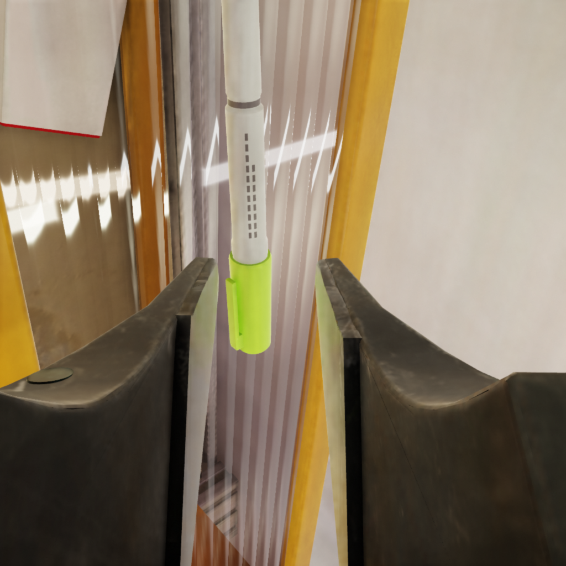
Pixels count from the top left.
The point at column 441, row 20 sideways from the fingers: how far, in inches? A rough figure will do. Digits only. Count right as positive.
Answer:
3
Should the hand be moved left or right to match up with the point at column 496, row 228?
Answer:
right
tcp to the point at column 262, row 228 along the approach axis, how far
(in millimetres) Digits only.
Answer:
22
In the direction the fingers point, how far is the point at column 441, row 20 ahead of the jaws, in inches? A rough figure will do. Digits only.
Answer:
5
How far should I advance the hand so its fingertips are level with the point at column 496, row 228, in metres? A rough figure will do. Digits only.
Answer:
0.07
